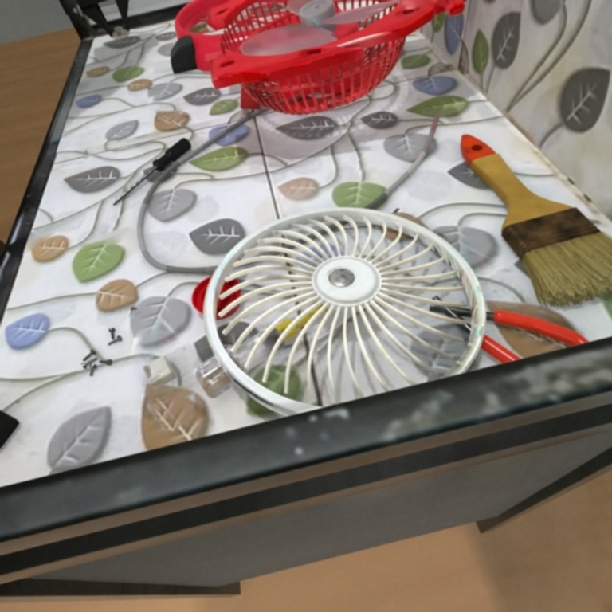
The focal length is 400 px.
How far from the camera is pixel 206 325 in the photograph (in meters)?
0.263

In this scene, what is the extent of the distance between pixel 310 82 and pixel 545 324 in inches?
11.81

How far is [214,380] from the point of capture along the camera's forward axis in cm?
25.4

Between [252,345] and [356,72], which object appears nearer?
[252,345]

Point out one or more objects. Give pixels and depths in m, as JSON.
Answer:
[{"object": "paint brush", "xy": [551, 267], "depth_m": 0.278}, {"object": "white fan cage", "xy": [342, 291], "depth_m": 0.260}, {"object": "gray cable", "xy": [173, 166], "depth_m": 0.428}, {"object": "small red handled pliers", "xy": [531, 324], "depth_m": 0.260}, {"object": "little white block", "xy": [154, 375], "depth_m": 0.272}, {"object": "black screwdriver", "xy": [181, 150], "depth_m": 0.439}]

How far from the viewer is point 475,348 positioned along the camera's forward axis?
0.241 metres

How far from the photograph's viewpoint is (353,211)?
0.334m

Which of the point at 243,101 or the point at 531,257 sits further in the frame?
the point at 243,101

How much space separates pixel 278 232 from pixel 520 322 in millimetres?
188

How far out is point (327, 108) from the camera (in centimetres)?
41.8

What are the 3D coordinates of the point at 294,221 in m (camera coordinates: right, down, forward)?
(-0.010, -0.072, 0.335)

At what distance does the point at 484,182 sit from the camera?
0.353m

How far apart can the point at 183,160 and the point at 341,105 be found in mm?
180

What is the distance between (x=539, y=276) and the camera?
27.6cm

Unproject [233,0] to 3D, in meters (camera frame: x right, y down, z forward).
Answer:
(-0.086, -0.364, 0.472)

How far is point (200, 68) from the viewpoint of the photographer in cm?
56.7

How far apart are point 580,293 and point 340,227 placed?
0.170 metres

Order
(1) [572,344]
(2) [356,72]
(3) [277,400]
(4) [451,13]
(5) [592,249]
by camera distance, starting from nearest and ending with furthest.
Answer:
(3) [277,400]
(1) [572,344]
(5) [592,249]
(4) [451,13]
(2) [356,72]
